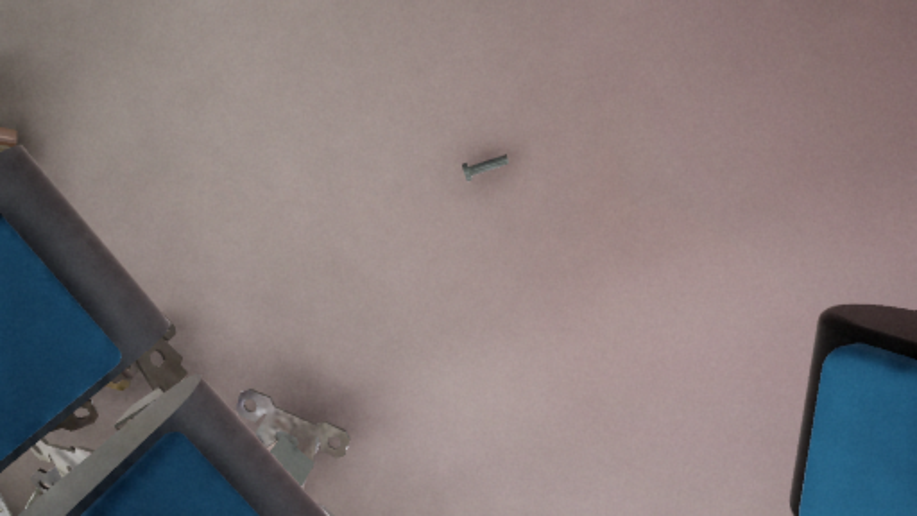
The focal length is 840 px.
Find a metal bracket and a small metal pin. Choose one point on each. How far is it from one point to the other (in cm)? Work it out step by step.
Metal bracket: pixel (310, 434), depth ≈ 23.7 cm
Small metal pin: pixel (488, 165), depth ≈ 23.0 cm
Difference across the image ≈ 9.0 cm
Depth difference = 23.7 − 23.0 = 0.7 cm
Distance = √(difference across the image² + depth difference²) = √(9.0² + 0.7²) = 9.0 cm
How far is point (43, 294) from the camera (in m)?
0.080
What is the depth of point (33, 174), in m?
0.085
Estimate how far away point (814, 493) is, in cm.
8.5
